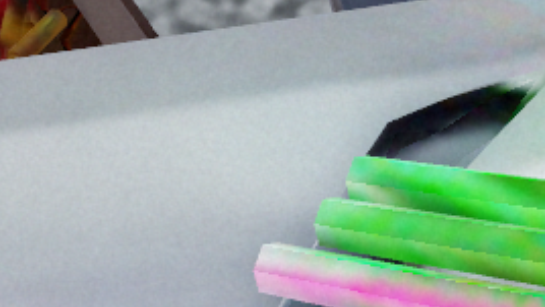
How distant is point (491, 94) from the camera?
27.3 cm

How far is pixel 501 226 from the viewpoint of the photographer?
0.707 feet

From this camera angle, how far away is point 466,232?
0.713ft

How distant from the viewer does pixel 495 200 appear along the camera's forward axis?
0.718 feet

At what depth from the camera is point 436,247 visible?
0.22m

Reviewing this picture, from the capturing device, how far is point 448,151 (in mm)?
263

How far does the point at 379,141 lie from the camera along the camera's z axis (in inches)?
10.59

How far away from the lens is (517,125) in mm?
258
